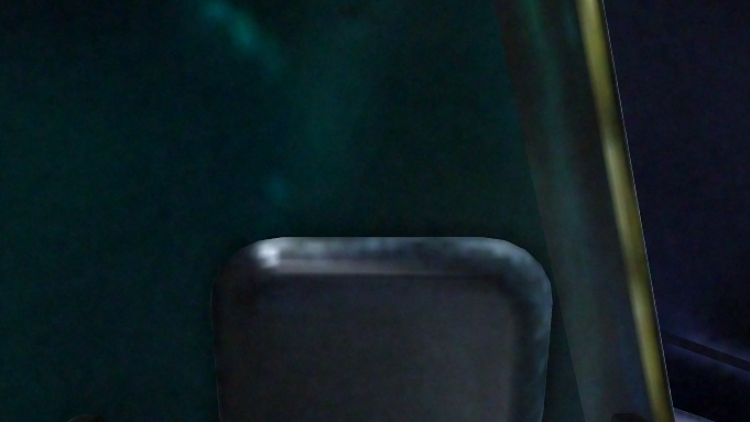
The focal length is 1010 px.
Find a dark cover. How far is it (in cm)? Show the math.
Pixel: (434, 396)
Edge pixels: (214, 355), (548, 355)
Size in the image = 548 - 214 = 334 px
Real size ≈ 4.5 cm
Distance = focal length × real size / size in the image = 1010 × 4.5 / 334 = 13.6 cm
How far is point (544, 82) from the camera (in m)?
0.124
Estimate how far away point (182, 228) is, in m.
0.132
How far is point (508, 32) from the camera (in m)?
0.122
